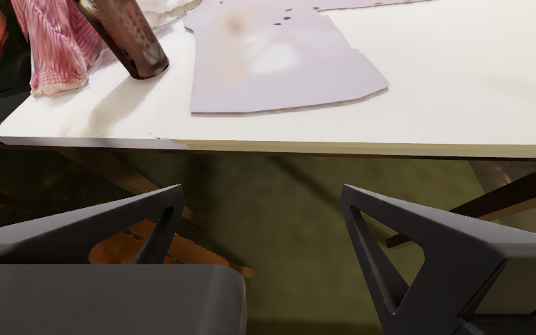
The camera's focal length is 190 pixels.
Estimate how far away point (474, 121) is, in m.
0.20
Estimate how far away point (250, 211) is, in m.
1.01
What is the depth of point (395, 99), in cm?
23.2
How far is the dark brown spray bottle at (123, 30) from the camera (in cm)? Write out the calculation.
Real span ≈ 6.9 cm
Endpoints: (106, 44), (143, 15)
Span in the image = √((143 - 106)² + (44 - 15)²) = 47 px
Depth = focal length × real span / span in the image = 190 × 6.9 / 47 = 27.9 cm
